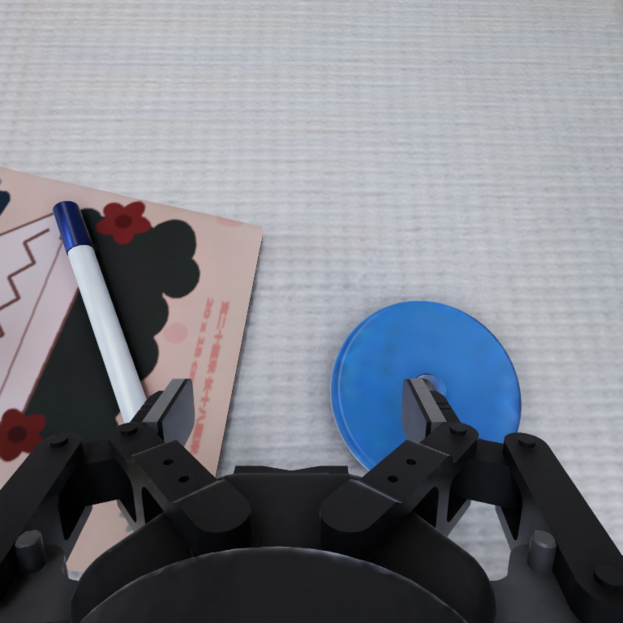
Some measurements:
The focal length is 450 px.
Measure pixel (474, 586) to pixel (328, 49), straight line. In m, please.
Answer:
Looks like 0.34 m.
Say the depth of pixel (328, 49). In m, please.
Answer:
It's roughly 0.33 m from the lens.
Let me know the depth of pixel (347, 189). In m, please.
Answer:
I'd say 0.29 m.
How far away from the viewer does pixel (474, 586) sit, in m?
Answer:
I'd say 0.09 m.
Estimate the distance between the camera and pixel (83, 358). In m, please.
Answer:
Depth: 0.25 m.
Need depth of pixel (432, 310) from the camera. In m, please.
Answer:
0.26 m or so.
What's the range from the camera to pixel (592, 586), in m?
Answer:
0.08 m or so.
